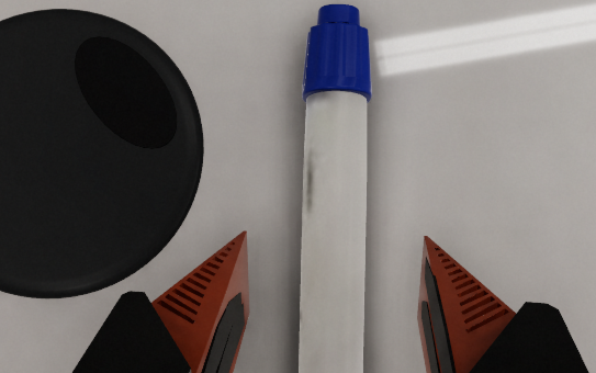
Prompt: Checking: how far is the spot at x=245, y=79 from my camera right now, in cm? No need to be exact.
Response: approximately 24 centimetres

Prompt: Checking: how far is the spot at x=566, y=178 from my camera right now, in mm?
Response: approximately 232 millimetres

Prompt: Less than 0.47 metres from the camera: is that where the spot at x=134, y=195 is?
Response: yes

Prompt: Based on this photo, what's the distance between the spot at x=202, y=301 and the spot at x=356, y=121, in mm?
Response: approximately 75 millimetres

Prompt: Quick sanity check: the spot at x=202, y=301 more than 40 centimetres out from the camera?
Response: no

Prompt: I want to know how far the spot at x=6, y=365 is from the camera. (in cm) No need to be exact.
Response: approximately 22 centimetres

